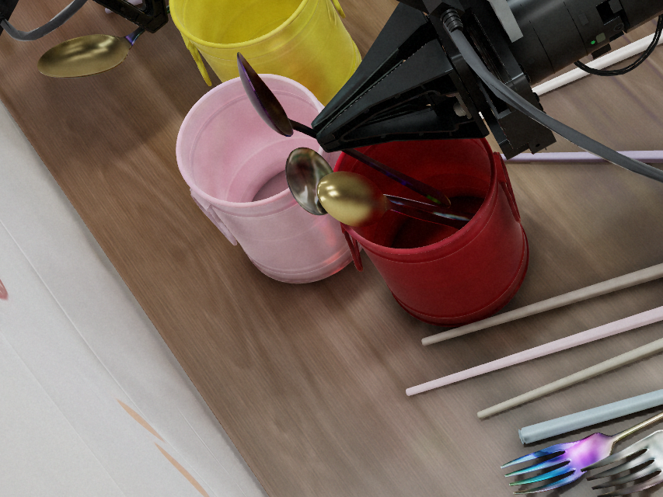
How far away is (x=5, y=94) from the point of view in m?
1.09

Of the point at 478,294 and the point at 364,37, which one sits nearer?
the point at 478,294

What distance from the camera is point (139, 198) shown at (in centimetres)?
102.1

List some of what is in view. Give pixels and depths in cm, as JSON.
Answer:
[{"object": "beige chopstick", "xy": [528, 310], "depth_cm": 89.7}, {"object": "rainbow fork", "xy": [583, 450], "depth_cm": 85.3}, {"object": "pink chopstick", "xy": [602, 330], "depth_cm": 87.7}, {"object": "silver fork", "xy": [662, 450], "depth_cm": 83.9}, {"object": "dark purple spoon", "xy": [275, 116], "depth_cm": 73.8}]

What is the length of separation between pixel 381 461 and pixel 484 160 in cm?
18.3

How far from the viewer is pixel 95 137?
41.51 inches

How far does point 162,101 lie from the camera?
105.2cm

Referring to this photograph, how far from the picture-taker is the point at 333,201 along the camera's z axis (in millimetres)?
822

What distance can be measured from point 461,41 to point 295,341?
322mm

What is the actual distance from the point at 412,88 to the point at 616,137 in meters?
0.25

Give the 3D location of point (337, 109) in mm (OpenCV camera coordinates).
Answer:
(3, -68, 753)

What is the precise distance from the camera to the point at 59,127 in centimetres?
106.7

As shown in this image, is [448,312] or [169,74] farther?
[169,74]

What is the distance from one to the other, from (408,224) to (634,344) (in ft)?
0.53

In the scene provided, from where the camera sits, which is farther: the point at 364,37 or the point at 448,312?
the point at 364,37

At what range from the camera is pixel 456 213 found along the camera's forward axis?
35.32 inches

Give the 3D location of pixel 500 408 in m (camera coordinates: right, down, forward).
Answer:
(0.096, 0.091, 0.876)

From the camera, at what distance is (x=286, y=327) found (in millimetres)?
945
